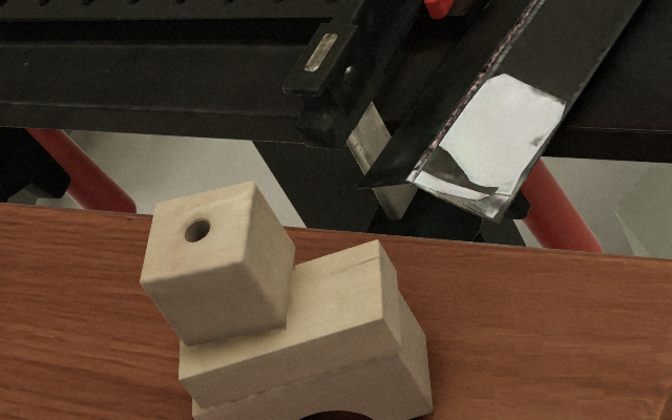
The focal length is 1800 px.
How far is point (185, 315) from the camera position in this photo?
484 mm

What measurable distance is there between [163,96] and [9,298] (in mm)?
147

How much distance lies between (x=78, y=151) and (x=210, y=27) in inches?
7.50

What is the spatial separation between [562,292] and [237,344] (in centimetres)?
9.5

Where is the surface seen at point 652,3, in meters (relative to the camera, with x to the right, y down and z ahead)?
(0.113, -0.074, 0.646)

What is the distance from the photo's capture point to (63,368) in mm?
576

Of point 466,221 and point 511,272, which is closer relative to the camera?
point 511,272

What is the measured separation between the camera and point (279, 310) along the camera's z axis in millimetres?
482

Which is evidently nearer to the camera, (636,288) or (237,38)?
(636,288)

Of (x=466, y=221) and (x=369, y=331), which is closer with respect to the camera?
(x=369, y=331)

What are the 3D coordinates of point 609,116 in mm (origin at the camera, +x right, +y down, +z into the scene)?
(94, -32, 618)

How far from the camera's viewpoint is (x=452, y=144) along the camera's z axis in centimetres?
61.7

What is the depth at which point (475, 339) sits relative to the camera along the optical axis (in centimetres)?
51.4

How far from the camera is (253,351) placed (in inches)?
19.04

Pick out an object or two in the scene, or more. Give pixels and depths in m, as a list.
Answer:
- wooden block (363, 289): 0.482 m
- square block (192, 281): 0.473 m

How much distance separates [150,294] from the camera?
47.8cm

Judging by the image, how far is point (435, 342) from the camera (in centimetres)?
52.0

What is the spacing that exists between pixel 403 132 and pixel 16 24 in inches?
8.90
